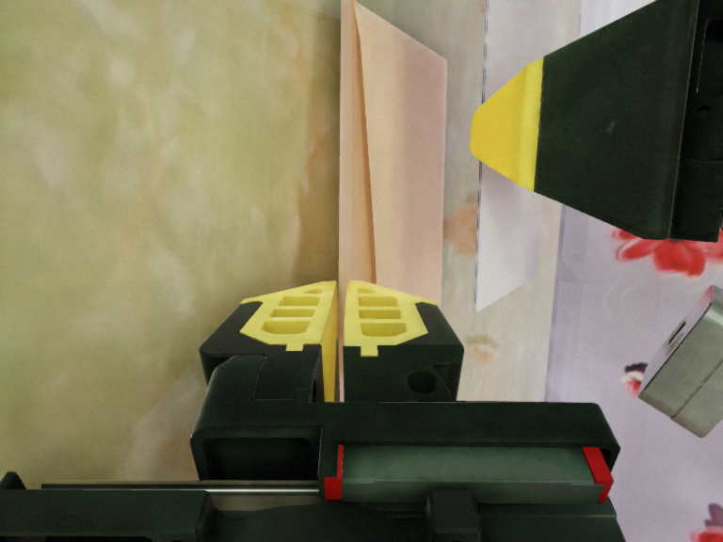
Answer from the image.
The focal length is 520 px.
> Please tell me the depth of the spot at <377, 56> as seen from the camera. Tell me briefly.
The spot at <377, 56> has a depth from the camera of 20.4 cm.
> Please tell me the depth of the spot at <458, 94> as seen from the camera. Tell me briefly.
The spot at <458, 94> has a depth from the camera of 30.5 cm.
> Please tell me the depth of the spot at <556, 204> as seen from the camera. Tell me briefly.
The spot at <556, 204> has a depth from the camera of 54.0 cm.
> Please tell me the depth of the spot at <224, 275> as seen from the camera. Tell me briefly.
The spot at <224, 275> has a depth from the camera of 16.6 cm.
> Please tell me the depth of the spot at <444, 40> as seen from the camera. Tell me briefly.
The spot at <444, 40> has a depth from the camera of 28.2 cm.
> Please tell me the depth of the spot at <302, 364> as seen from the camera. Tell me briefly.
The spot at <302, 364> has a depth from the camera of 9.8 cm.
